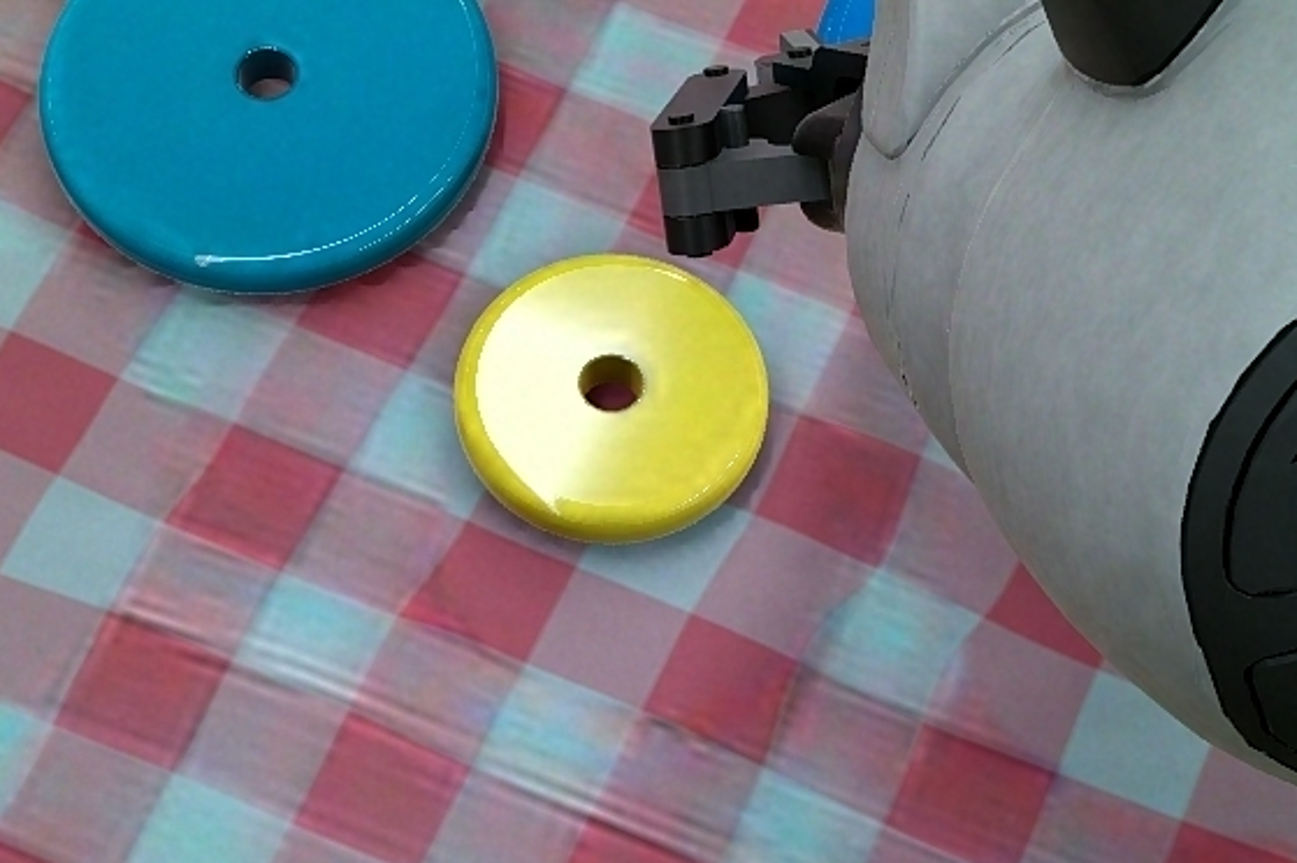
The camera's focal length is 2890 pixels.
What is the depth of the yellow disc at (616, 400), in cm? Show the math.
Physical span ≈ 7.5 cm
Edges: (455, 400), (767, 400)
Span in the image = 767 − 455 = 312 px
Distance = focal length × physical span / span in the image = 2890 × 7.5 / 312 = 69.5 cm
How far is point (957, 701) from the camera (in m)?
0.68
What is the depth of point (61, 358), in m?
0.72
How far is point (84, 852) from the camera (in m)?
0.66
